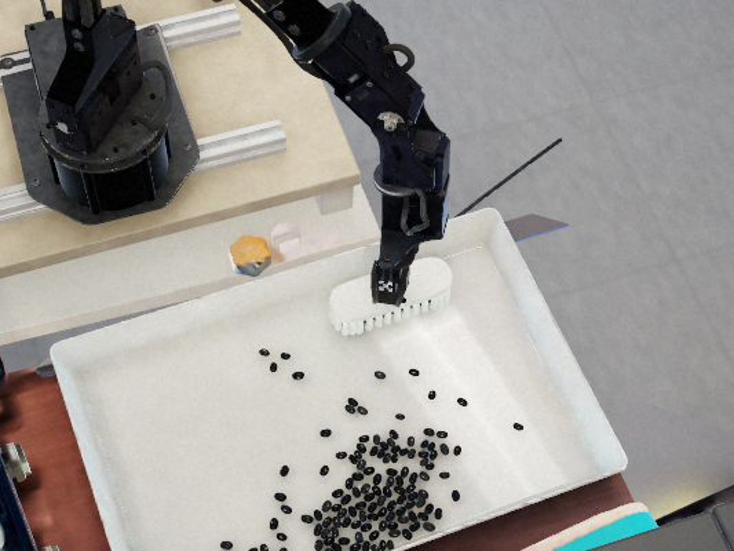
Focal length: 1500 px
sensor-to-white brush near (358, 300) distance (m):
1.199
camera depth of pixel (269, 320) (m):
1.218
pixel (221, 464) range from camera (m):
1.150
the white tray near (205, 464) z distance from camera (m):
1.149
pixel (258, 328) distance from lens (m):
1.214
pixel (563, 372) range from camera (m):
1.184
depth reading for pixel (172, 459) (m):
1.151
